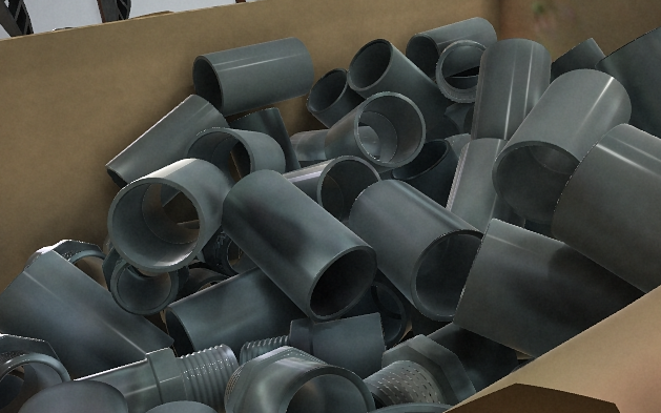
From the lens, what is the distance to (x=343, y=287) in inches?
7.44

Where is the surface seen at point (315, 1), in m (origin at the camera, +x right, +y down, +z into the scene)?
(-0.008, -0.106, 0.304)

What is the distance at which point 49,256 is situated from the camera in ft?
0.59

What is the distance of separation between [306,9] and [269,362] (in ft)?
0.70

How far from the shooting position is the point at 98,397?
128mm

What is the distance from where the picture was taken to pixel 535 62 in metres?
0.23

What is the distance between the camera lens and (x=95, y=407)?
0.412 ft

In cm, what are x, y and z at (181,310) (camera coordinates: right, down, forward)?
(-4.6, 3.2, 18.1)

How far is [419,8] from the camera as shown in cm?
34.6

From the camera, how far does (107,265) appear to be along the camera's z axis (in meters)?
0.20

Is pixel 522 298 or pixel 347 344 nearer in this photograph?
pixel 522 298

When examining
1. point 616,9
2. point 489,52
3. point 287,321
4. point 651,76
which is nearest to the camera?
point 287,321

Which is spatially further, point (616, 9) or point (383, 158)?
point (616, 9)

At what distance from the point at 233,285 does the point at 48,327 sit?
0.06 metres

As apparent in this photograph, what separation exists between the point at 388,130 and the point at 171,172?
0.347ft

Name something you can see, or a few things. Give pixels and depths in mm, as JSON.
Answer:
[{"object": "grey pipe coupler", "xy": [249, 88], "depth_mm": 255}]

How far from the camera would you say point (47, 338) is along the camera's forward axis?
0.17 meters
